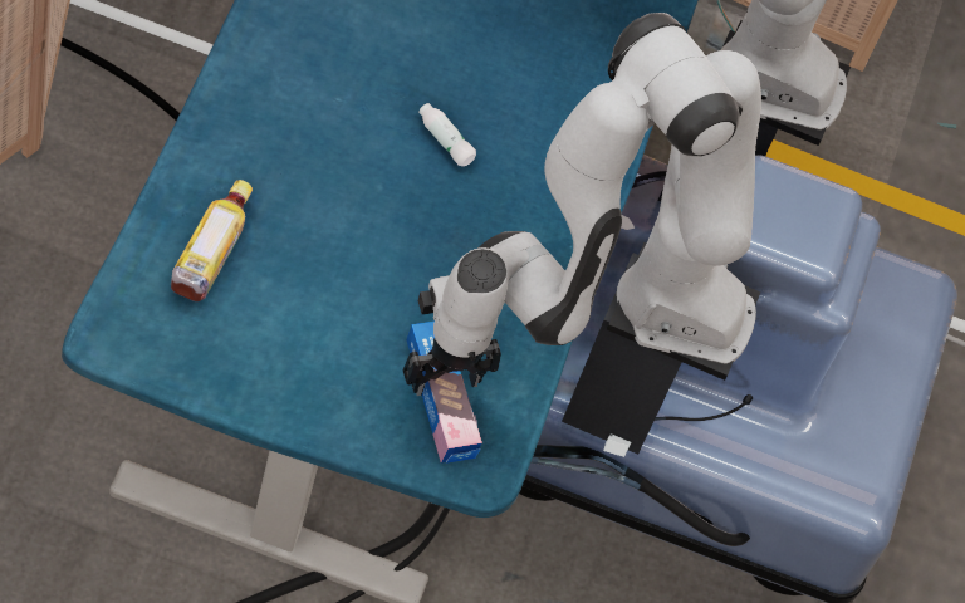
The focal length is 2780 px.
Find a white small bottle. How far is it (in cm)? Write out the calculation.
Position in the image: (442, 135)
Edges: (426, 110), (471, 162)
Size in the image = √((471 - 426)² + (162 - 110)²) = 69 px
Real size ≈ 11.3 cm
Depth = focal length · real size / size in the image = 2780 · 11.3 / 69 = 455.3 cm
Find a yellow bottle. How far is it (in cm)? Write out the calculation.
Position in the image: (223, 216)
Edges: (192, 235), (228, 255)
Size in the image = √((228 - 192)² + (255 - 235)²) = 41 px
Real size ≈ 6.5 cm
Depth = focal length · real size / size in the image = 2780 · 6.5 / 41 = 440.7 cm
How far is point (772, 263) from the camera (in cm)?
446.3
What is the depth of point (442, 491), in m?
4.169
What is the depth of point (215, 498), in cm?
489.0
